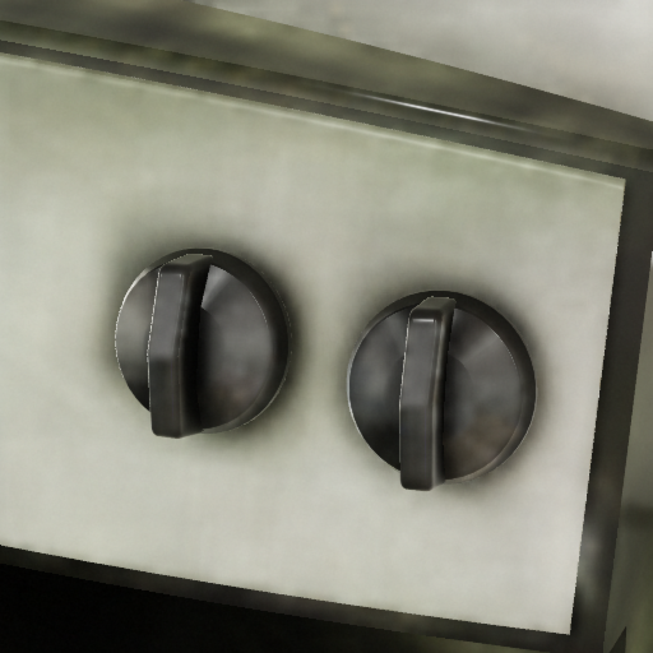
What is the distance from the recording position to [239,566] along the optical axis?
1.910 ft

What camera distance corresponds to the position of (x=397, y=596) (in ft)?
1.86

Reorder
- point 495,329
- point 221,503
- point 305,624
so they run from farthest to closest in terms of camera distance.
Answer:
point 305,624 > point 221,503 > point 495,329

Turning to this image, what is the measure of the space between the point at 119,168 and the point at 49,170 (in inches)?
0.91

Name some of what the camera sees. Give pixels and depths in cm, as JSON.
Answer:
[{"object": "range knob", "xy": [197, 357], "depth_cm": 55.7}]

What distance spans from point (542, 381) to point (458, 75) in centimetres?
9.3

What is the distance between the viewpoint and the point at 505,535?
0.56m

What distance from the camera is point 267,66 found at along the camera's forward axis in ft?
1.88

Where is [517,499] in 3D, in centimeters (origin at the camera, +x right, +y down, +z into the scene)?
(5.3, 4.8, 55.4)

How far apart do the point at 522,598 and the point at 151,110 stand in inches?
6.89

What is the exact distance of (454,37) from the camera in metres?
0.61

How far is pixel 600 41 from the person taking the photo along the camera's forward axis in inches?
23.03

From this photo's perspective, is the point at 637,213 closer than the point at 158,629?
Yes

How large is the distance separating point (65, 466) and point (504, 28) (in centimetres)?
18.5

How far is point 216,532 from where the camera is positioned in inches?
22.96

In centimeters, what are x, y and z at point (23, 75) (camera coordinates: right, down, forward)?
(-9.0, -7.4, 59.0)

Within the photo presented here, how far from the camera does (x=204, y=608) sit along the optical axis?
2.146ft

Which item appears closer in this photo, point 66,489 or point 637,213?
point 637,213
